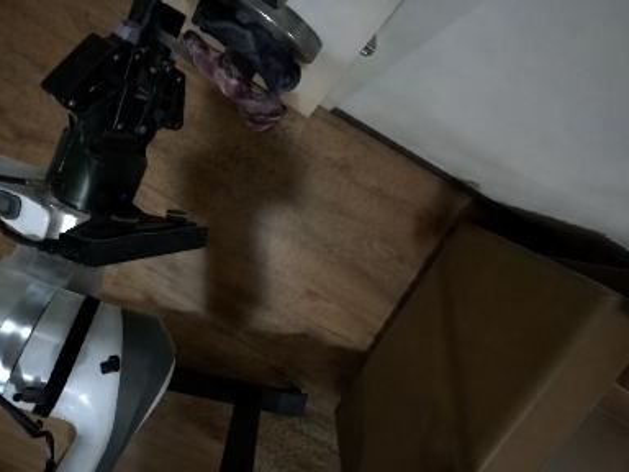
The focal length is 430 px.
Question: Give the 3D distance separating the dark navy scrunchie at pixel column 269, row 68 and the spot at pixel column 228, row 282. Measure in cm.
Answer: 111.8 centimetres

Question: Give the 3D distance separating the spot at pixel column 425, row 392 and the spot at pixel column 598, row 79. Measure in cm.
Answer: 80.9 centimetres

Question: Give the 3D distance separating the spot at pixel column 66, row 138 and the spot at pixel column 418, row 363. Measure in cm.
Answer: 92.8 centimetres

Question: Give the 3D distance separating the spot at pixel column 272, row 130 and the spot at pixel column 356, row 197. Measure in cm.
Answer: 32.1 centimetres

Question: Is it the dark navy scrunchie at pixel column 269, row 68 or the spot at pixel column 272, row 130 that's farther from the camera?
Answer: the spot at pixel column 272, row 130

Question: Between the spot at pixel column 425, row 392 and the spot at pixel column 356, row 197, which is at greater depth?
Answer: the spot at pixel column 356, row 197

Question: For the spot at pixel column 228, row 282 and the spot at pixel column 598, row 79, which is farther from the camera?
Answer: the spot at pixel column 228, row 282

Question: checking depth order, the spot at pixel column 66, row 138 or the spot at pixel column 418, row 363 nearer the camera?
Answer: the spot at pixel column 66, row 138

